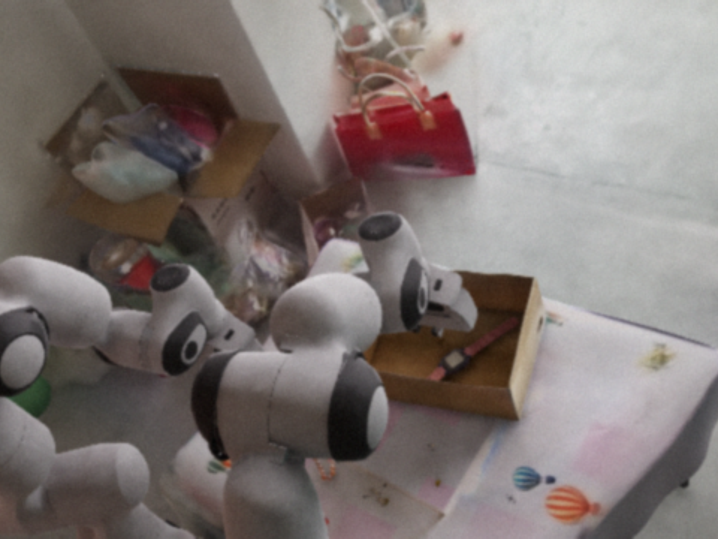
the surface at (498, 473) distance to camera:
151 cm
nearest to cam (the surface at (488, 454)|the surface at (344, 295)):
the surface at (344, 295)
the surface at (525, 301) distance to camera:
165 cm
